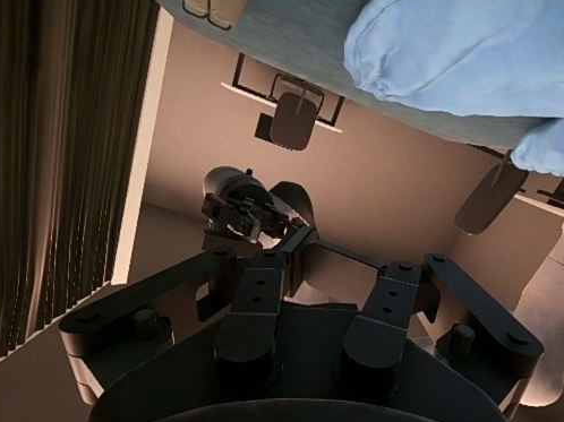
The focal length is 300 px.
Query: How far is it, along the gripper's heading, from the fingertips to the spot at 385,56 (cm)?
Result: approximately 17.7 cm
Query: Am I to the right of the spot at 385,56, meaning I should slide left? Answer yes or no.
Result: no
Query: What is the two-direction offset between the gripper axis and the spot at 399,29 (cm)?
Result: 6.8 cm to the right, 12.3 cm up
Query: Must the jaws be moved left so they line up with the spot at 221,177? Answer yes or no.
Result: yes
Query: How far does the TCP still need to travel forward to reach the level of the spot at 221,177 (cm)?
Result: approximately 32.2 cm
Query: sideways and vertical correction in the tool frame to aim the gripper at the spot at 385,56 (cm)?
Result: 7.1 cm to the right, 11.5 cm up
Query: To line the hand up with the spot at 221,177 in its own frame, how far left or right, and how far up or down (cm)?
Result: 13.6 cm to the left, 2.2 cm down
